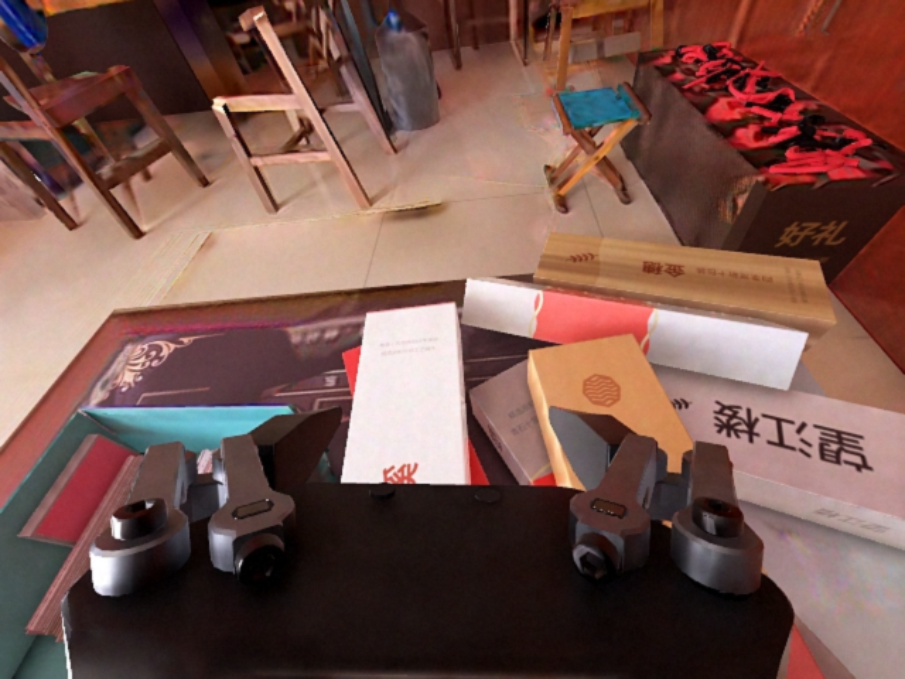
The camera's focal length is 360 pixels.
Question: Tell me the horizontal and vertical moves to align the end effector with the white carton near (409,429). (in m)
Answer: 0.030 m to the left / 0.049 m down

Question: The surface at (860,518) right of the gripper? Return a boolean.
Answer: true

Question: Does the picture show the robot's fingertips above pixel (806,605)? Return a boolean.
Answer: true

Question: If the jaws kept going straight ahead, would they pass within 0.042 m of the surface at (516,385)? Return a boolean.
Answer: false

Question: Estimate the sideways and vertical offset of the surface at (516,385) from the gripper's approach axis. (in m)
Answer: 0.063 m to the right / 0.031 m down

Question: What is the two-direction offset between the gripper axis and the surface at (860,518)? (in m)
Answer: 0.290 m to the right / 0.104 m down

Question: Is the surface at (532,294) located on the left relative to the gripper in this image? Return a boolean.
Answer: false

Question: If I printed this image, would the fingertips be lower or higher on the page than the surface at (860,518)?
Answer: higher

